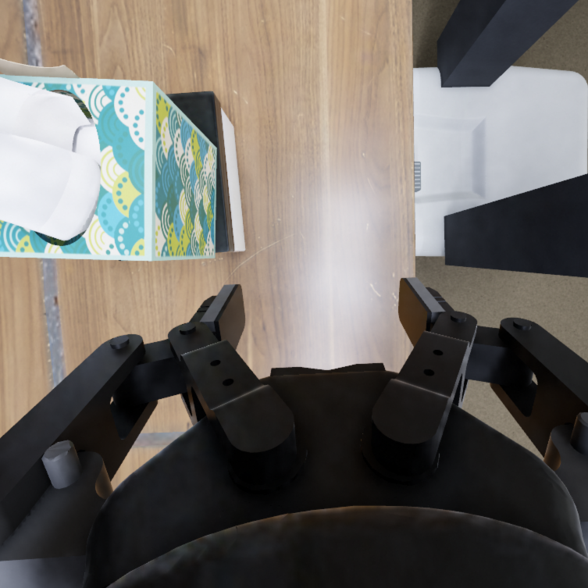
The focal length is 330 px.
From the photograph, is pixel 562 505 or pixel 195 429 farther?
pixel 195 429

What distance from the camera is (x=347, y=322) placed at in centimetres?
42.5

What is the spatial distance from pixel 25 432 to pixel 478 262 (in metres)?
0.789

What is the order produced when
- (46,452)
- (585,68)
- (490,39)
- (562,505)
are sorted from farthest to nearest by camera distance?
(585,68) > (490,39) > (46,452) > (562,505)

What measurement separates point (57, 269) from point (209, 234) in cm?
24.9

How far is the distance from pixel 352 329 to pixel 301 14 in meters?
0.403

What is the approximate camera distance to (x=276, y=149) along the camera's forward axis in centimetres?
40.3

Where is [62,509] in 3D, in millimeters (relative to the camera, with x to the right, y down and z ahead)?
(-42, 39, 70)

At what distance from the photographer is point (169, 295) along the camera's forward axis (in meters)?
0.439

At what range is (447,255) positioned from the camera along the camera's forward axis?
34.30 inches

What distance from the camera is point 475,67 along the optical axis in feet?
2.384

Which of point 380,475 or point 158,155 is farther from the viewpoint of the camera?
point 158,155

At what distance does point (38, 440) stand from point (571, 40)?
186.3 centimetres

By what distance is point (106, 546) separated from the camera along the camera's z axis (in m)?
0.056

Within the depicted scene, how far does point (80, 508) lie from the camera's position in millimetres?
69

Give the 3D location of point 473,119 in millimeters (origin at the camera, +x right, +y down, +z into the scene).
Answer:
(513, -500, 832)

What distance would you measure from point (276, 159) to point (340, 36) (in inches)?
6.86

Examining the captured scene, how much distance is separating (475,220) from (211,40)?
2.027 ft

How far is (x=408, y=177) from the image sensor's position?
394mm

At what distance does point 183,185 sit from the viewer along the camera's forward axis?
0.257m

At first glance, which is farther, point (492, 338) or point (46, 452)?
point (492, 338)

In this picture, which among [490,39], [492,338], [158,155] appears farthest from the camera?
[490,39]

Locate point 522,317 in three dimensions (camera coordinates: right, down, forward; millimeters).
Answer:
(942, 90, 1253)
